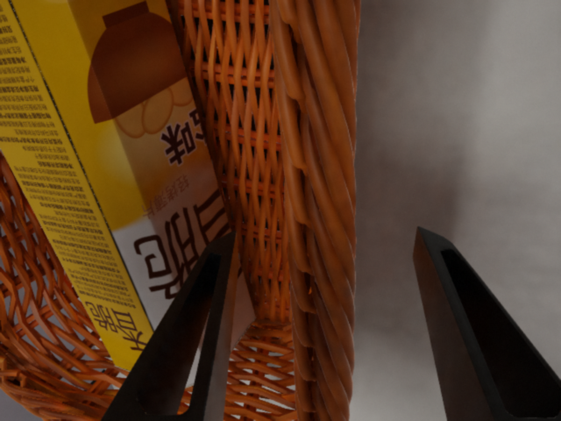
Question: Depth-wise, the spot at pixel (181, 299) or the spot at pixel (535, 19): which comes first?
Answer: the spot at pixel (181, 299)

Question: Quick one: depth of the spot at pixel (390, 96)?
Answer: 179 millimeters

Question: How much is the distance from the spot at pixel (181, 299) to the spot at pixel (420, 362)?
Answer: 173 millimeters

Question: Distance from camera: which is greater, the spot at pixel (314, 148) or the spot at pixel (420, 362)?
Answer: the spot at pixel (420, 362)

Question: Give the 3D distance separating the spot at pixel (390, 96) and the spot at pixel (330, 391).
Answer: 101 millimeters

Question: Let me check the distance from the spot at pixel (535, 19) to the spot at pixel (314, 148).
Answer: 92 millimeters

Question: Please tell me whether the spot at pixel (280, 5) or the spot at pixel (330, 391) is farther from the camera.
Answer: the spot at pixel (330, 391)

